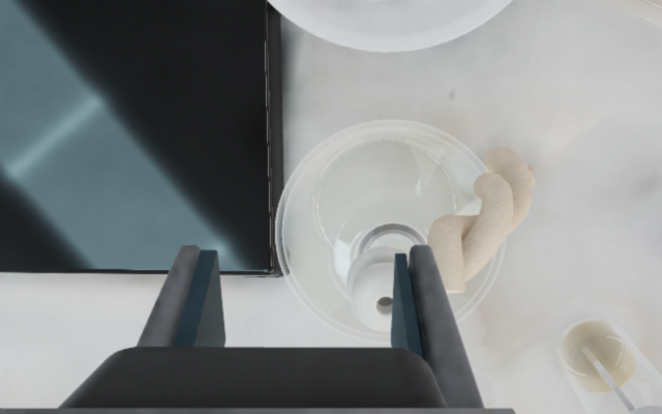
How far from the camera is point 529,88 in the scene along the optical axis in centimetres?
27.0

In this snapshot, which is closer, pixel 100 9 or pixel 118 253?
pixel 100 9

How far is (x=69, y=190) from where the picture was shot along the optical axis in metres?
0.274

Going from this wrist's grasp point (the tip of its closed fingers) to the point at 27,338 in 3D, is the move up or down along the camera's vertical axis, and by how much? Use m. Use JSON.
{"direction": "down", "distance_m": 0.039}

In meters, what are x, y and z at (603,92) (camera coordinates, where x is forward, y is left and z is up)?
(0.270, -0.102, 0.043)

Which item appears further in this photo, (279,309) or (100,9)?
(279,309)

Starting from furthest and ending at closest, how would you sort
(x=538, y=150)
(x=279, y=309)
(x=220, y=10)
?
1. (x=279, y=309)
2. (x=538, y=150)
3. (x=220, y=10)

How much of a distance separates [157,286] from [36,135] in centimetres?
7.6

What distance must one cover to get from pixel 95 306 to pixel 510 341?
0.172 m

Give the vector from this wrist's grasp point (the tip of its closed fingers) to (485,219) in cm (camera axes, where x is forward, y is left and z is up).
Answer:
(6.4, -4.8, 1.3)

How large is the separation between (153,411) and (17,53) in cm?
25.8

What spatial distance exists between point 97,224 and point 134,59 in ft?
0.212

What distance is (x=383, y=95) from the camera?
0.896ft

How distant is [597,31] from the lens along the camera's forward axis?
264 millimetres

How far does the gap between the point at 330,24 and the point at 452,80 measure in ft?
0.347

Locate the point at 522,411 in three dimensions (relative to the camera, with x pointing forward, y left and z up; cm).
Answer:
(30.5, -8.1, -8.6)

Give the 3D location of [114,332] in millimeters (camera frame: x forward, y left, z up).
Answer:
(302, 91, -53)

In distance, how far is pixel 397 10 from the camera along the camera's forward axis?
7.00 inches

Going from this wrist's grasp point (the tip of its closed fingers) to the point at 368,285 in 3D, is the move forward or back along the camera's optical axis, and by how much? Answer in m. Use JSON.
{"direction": "forward", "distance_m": 0.051}

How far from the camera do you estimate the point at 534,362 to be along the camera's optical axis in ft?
0.980

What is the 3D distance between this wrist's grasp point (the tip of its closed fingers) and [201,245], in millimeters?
148

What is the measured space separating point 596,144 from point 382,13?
5.25 inches

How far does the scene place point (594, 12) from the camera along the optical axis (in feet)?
0.862

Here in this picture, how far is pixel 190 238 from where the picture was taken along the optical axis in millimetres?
277

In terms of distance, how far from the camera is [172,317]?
0.113 m

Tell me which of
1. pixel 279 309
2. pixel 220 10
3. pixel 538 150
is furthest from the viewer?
pixel 279 309
